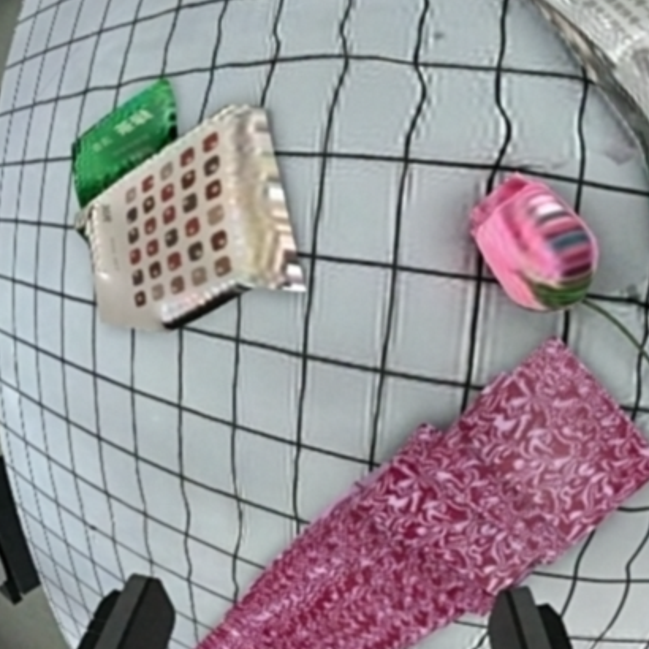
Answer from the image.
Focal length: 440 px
How far do the fingertips need to slide left or right to match up with the pink strip @ 298,614?
Left 0.030 m
Starting from the current fingertip position, how should the arm move in the gripper frame to reach the flat rectangular packet @ 157,250?
Left 0.104 m; up 0.061 m; forward 0.154 m
How far ahead, along the approach direction, is the pink strip @ 298,614 from the gripper fingers?
0.087 m
Determine whether the pink rose flower or the green packet @ 138,135 is closer to the gripper's fingertip.
The pink rose flower
the depth at the pink patterned rectangle @ 553,404?
0.175 m
